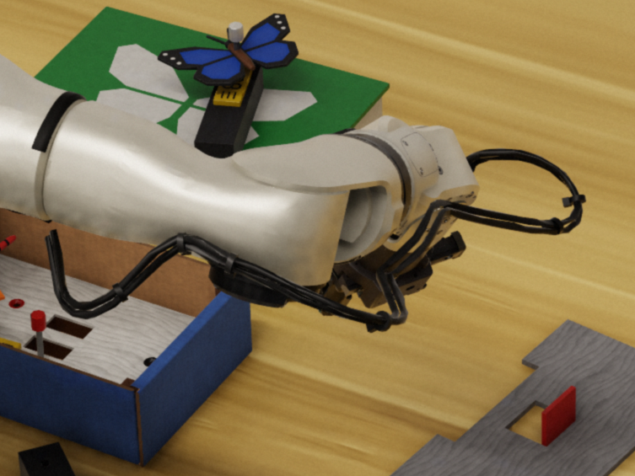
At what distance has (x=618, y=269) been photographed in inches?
100.48

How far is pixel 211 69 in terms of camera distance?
257.2 centimetres

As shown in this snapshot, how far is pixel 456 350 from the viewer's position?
8.171ft

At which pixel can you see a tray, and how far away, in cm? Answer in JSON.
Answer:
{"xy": [104, 423], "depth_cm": 240.3}

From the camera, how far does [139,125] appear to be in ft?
6.605

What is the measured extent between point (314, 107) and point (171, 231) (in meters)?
0.618

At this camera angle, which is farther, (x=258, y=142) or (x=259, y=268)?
(x=258, y=142)

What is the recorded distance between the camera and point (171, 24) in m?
2.802

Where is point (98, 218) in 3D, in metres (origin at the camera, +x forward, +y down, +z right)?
(2.007, -0.010, -0.112)

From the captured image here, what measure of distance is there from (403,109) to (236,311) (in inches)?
11.94

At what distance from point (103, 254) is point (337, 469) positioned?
0.751 ft

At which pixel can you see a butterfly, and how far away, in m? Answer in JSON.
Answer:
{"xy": [225, 72], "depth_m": 2.569}

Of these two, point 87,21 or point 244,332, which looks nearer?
point 244,332

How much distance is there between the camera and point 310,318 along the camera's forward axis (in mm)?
2522

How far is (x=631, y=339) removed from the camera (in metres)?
2.492

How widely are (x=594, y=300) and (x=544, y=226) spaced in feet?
1.217

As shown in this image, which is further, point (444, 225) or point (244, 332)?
point (244, 332)

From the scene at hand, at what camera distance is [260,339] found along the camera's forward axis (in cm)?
250.6

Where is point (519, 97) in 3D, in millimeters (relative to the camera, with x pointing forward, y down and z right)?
(2713, -97, 140)
